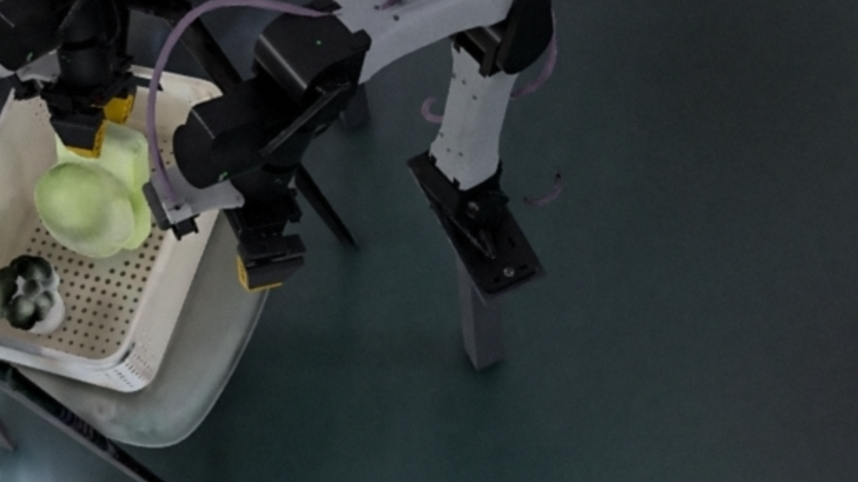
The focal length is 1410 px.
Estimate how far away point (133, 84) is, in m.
1.614
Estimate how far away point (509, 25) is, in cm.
129.4
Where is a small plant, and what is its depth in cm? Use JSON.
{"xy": [10, 296], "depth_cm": 160.5}
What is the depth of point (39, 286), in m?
1.605
